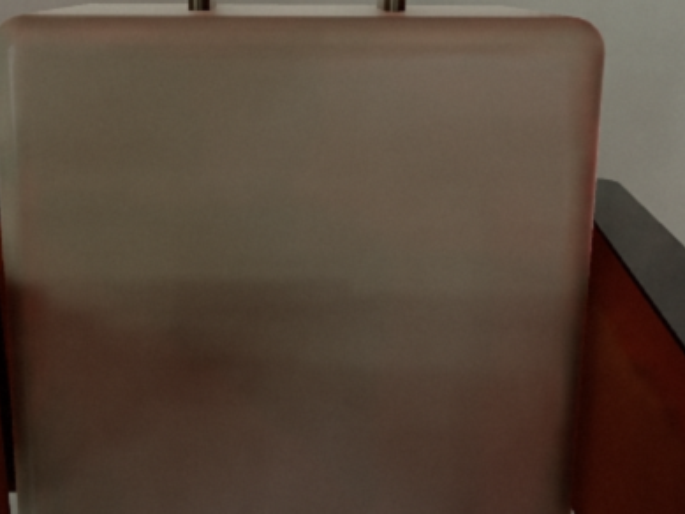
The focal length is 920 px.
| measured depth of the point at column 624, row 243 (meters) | 0.062 |
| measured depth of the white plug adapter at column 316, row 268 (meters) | 0.054 |
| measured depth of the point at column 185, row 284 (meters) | 0.054 |
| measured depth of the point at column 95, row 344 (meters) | 0.055 |
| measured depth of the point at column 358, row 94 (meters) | 0.051 |
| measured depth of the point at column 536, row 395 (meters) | 0.057 |
